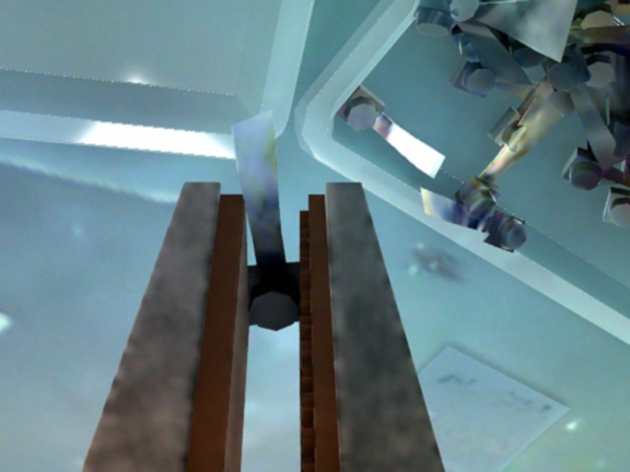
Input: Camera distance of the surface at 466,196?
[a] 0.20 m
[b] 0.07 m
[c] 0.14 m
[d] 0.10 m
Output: a
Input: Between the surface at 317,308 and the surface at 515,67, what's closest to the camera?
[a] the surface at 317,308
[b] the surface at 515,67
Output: a
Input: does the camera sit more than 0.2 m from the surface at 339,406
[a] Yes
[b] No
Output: b
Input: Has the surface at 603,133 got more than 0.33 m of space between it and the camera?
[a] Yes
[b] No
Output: b
